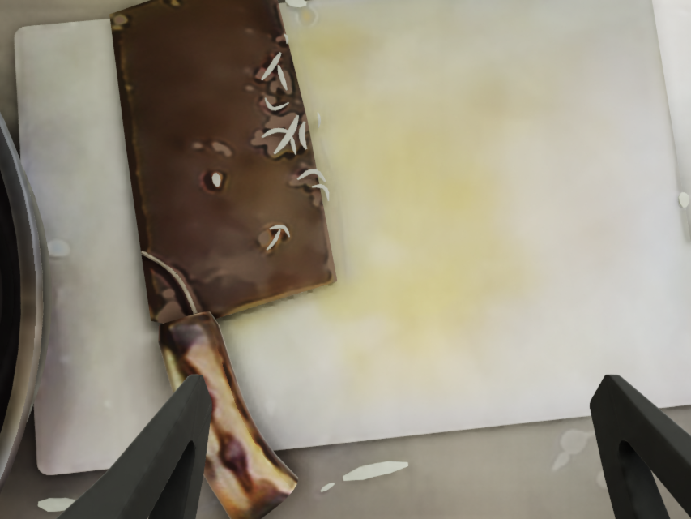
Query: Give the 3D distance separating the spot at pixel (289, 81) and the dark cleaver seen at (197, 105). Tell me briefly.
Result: About 2.3 inches apart.
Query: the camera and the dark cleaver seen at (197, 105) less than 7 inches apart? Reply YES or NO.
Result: NO
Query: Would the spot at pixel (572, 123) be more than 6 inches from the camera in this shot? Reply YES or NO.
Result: YES
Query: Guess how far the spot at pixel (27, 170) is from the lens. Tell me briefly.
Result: Roughly 12.2 inches from the viewpoint.
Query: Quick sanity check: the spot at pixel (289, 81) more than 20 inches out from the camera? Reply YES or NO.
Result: NO
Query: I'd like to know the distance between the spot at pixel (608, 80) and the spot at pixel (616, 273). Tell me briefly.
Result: Estimated: 4.8 inches.
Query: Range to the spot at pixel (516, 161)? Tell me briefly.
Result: Roughly 12.1 inches from the viewpoint.
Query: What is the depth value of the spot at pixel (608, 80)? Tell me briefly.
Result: 12.2 inches or so.
